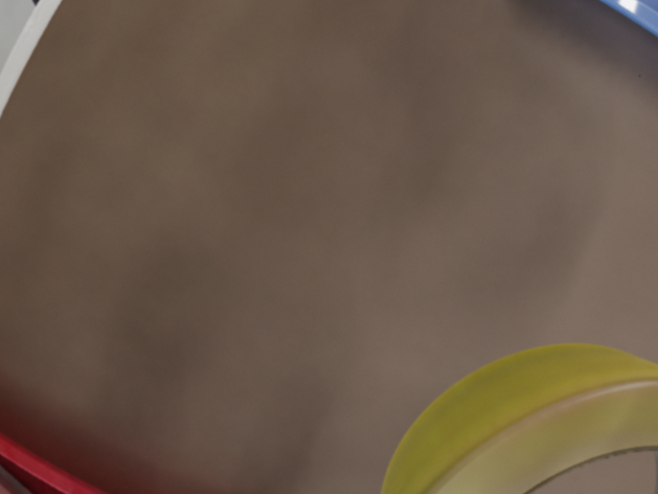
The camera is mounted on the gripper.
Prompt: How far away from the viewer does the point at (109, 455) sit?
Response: Around 29.3 cm.

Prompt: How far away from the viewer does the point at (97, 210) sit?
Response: Around 29.5 cm.

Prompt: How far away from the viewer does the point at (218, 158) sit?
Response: Around 28.4 cm.

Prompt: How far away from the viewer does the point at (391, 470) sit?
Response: Around 13.1 cm.

